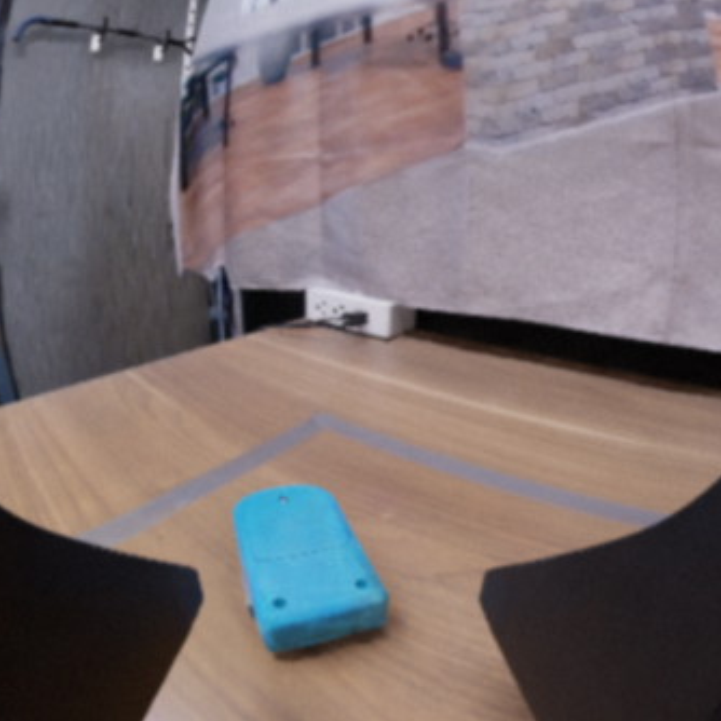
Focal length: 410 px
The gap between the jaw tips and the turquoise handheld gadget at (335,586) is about 5.0 centimeters.
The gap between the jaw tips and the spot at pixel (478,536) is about 13.4 centimeters.
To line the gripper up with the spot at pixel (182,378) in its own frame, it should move 16.0 centimeters to the left and 1.8 centimeters down.
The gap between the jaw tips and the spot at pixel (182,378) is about 33.4 centimeters.
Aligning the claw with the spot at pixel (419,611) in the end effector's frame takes 3.4 centimeters to the right and 6.4 centimeters down.
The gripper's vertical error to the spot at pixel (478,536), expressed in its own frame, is 5.7 centimeters down.
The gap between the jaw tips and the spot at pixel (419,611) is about 8.9 centimeters.
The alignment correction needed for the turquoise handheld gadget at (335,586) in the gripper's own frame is 0.2 centimeters to the left and 3.3 centimeters down.
